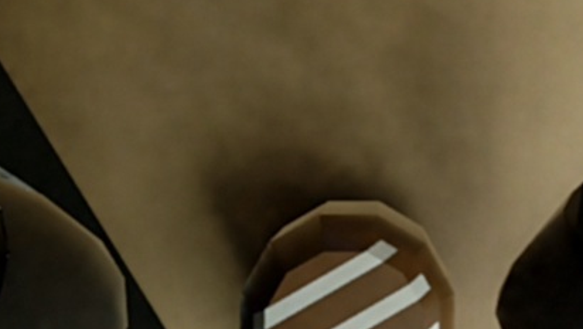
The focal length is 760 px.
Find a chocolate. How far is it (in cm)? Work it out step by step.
Location: (344, 319)
Opposite edges: (240, 294), (454, 294)
Size in the image = 454 - 240 = 214 px
True size ~ 2.7 cm
Distance = focal length * true size / size in the image = 760 * 2.7 / 214 = 9.6 cm
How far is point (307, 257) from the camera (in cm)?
9.1
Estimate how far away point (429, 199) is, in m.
0.114
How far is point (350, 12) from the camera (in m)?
0.115
